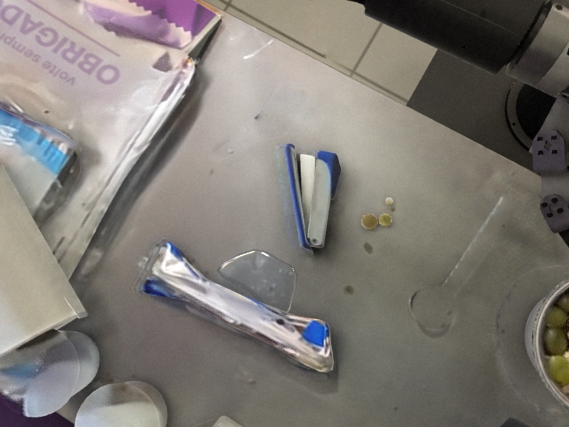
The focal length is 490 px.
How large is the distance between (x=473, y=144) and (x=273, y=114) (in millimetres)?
221

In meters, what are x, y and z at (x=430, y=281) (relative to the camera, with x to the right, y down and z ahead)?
(0.153, 0.071, 0.512)

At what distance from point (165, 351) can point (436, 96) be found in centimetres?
74.4

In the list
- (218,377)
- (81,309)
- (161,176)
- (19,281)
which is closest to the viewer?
(19,281)

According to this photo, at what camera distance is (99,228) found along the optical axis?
53.8 cm

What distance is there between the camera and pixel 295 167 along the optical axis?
50.9cm

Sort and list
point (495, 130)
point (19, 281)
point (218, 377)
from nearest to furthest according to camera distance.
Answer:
point (19, 281), point (218, 377), point (495, 130)

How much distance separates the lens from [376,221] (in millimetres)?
521

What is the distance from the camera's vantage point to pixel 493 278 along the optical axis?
509mm

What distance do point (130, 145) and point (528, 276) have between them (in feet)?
1.457

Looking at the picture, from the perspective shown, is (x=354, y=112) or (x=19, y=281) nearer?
(x=19, y=281)

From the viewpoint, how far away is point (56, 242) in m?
0.518

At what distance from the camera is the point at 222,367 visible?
50.9 cm

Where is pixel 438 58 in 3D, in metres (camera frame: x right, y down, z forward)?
(0.316, -0.316, 0.997)

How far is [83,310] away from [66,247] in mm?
78

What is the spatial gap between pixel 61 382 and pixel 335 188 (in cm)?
32.1

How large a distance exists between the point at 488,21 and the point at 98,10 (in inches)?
18.50

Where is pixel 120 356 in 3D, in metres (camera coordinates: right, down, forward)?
(-0.173, 0.151, 0.516)

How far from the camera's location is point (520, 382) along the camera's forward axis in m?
0.493

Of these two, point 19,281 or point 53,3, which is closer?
point 19,281

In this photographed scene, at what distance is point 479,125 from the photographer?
0.972 meters

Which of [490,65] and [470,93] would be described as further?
[470,93]

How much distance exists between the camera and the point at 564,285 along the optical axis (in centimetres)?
44.4
